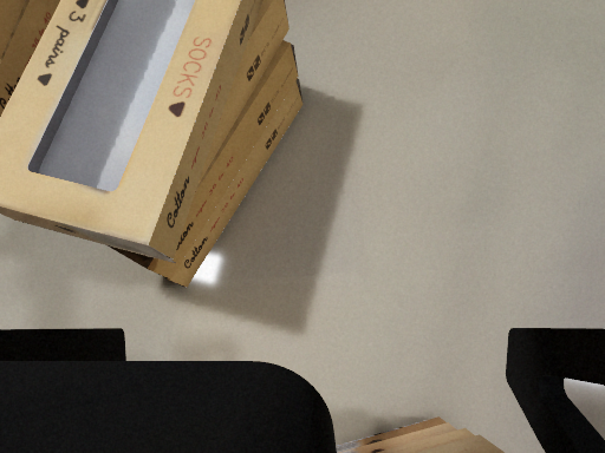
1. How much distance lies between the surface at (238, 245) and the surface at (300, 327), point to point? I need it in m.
0.078 meters
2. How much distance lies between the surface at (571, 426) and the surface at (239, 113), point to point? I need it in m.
0.237 meters
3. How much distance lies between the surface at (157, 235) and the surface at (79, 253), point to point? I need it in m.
0.186 meters
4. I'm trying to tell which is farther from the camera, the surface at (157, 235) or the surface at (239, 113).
the surface at (239, 113)
